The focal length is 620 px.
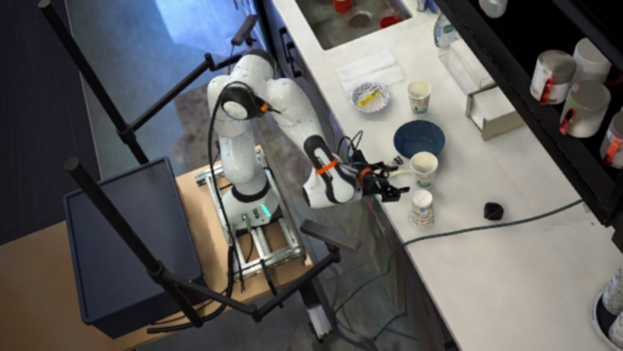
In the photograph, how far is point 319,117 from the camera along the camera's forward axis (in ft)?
9.341

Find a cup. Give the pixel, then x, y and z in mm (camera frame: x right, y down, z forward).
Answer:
(429, 169), at (400, -21, 2082)

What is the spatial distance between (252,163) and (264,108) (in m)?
0.311

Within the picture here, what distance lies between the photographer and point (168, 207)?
2120 mm

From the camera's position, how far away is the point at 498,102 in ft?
6.978

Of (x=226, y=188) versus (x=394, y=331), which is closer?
(x=226, y=188)

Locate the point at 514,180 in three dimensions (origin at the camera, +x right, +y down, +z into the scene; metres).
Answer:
(0.677, 0.018, 2.053)

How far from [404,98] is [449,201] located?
0.479 metres

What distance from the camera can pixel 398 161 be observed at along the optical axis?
2153mm

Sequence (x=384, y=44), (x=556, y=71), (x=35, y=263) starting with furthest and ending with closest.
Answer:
(x=384, y=44) → (x=35, y=263) → (x=556, y=71)

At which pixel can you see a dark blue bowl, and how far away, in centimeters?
(427, 133), 218.2 centimeters

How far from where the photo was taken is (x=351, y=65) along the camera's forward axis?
2455 millimetres

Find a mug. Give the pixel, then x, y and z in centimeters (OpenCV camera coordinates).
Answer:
(582, 123), at (57.2, -11.0, 129.9)

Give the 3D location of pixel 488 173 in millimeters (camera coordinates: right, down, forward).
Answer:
(599, -8, 2085)

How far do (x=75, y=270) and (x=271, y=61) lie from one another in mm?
965

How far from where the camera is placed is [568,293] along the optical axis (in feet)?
5.939

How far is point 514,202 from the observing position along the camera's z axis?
79.03 inches

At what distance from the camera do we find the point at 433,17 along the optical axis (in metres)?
2.551

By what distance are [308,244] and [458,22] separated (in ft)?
5.371

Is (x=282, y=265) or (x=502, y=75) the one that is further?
(x=282, y=265)

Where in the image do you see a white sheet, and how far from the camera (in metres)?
(378, 73), 2.413 metres
